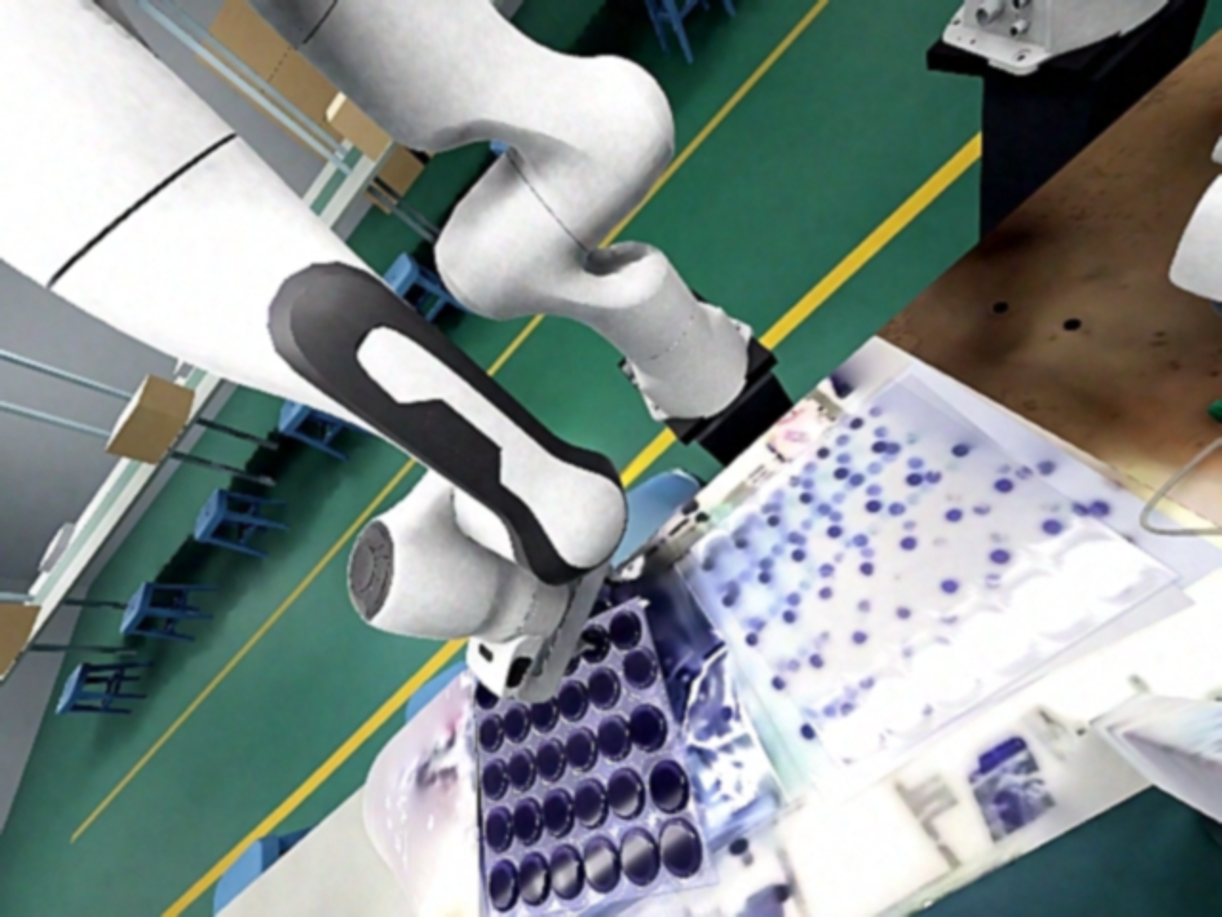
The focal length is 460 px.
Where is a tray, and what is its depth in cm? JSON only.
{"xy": [646, 765], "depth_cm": 51.6}
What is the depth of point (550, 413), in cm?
209.3
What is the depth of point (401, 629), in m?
0.331
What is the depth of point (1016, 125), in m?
0.642
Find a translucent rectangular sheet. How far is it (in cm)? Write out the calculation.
Pixel: (875, 631)
Edge pixels: (765, 662), (1037, 477)
Size in pixels = √((1037 - 765)² + (662 - 477)²) = 329 px
Real size ≈ 31.3 cm
Distance = focal length · real size / size in pixels = 460 · 31.3 / 329 = 43.8 cm
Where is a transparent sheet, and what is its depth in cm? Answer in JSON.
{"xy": [1014, 438], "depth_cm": 45.1}
